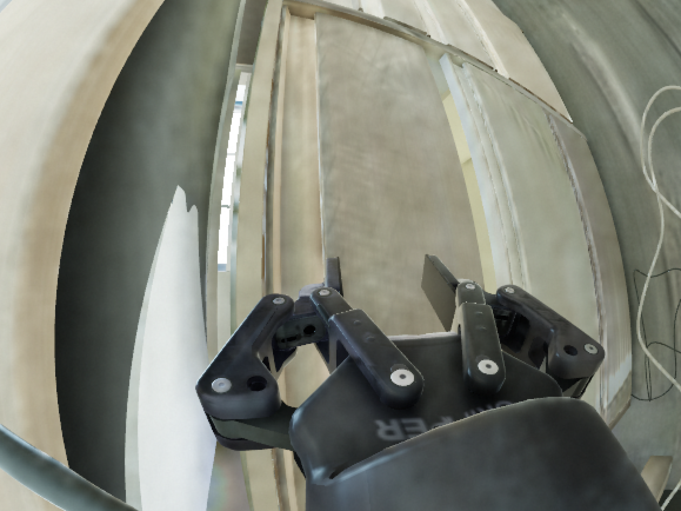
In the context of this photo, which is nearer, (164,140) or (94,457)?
(94,457)

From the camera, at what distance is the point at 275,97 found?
0.231 meters

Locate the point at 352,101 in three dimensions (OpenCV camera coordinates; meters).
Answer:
(0.011, -0.146, 0.261)

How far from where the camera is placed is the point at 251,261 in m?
0.186

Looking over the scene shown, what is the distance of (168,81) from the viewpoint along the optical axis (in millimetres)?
308

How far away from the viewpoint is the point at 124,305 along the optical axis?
239mm

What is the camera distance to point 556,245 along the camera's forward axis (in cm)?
32.8

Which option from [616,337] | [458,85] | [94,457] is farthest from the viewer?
[616,337]

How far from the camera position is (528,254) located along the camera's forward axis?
0.966ft

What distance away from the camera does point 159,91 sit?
27.9 cm

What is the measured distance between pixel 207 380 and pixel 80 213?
168mm

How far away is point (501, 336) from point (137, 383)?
315 millimetres

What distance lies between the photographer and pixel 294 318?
11.5cm

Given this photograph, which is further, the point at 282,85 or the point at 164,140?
the point at 164,140

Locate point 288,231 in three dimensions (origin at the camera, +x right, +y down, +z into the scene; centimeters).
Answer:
(-3.8, -1.8, 22.1)

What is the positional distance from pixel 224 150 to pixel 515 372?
1.670 meters

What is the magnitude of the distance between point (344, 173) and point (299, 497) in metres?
0.254
